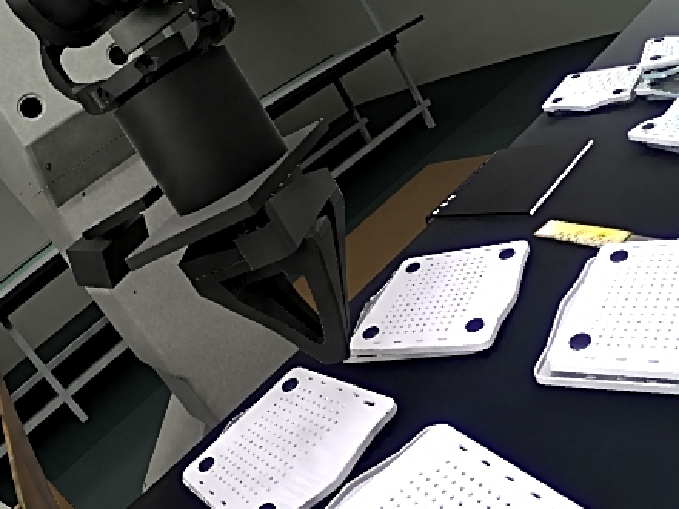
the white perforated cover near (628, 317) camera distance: 25 centimetres
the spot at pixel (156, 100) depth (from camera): 21 centimetres
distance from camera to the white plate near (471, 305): 34 centimetres
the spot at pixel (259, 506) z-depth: 27 centimetres
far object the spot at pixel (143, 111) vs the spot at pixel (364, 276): the spot at pixel (364, 276)
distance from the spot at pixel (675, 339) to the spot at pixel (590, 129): 34 centimetres
